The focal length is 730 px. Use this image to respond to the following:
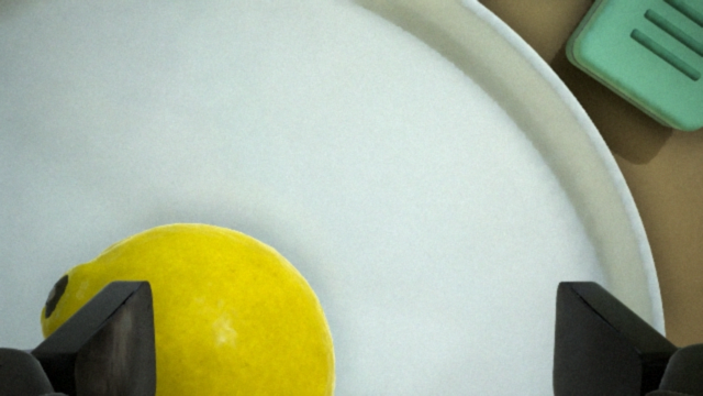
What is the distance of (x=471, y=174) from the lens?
0.209 m

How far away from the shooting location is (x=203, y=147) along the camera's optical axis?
0.209m

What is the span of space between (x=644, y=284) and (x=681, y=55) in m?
0.062

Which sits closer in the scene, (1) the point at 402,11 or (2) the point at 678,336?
(1) the point at 402,11

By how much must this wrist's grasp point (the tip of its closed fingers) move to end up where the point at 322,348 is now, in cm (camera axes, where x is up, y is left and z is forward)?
(-1.3, 0.8, 4.0)

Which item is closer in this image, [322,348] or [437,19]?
[322,348]

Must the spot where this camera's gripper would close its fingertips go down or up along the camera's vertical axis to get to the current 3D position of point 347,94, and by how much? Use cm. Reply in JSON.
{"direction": "up", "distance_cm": 5.2}

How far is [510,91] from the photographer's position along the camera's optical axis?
201mm

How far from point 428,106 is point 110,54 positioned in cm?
9.0

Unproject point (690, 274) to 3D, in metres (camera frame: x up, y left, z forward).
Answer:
(-0.023, -0.102, 0.221)

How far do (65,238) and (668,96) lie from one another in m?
0.174

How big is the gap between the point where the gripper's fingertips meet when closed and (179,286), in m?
0.048

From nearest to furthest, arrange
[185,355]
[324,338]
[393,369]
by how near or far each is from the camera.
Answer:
[185,355]
[324,338]
[393,369]

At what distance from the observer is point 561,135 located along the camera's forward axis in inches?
7.85

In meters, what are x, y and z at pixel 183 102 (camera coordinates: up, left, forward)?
(0.027, 0.047, 0.206)

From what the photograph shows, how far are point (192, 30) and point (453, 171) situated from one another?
0.272 ft

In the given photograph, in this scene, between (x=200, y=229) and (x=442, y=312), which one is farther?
(x=442, y=312)

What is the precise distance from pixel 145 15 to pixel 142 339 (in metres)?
0.115

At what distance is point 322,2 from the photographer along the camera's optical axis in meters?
0.200

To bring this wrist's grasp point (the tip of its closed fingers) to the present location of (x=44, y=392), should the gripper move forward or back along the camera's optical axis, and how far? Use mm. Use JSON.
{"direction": "back", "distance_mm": 62}

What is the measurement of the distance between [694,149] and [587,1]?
0.176 ft

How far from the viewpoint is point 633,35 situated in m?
0.191

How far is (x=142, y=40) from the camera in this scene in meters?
0.203

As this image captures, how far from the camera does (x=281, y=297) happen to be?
0.169 m

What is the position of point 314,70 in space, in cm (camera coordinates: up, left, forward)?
(3.5, 1.0, 20.4)

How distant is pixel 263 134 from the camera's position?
208 millimetres

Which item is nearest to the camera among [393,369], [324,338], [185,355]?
[185,355]
